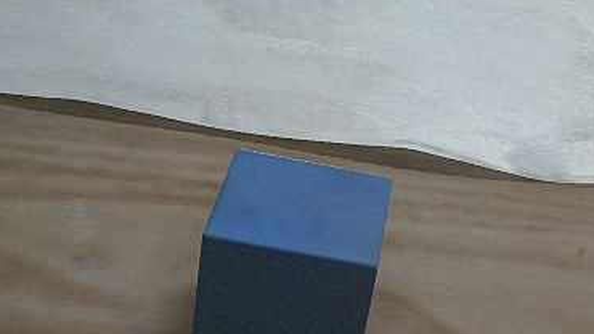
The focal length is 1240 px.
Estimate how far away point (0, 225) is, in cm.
21.2
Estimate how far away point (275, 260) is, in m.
0.179
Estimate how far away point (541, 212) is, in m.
0.250
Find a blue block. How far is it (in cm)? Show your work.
Pixel: (278, 267)
Edge pixels: (199, 256), (373, 288)
Apparent span = sqrt((373 - 199)^2 + (288 - 256)^2) = 177 px
Real span ≈ 2.6 cm
Distance = focal length * real span / apparent span = 1240 * 2.6 / 177 = 18.2 cm
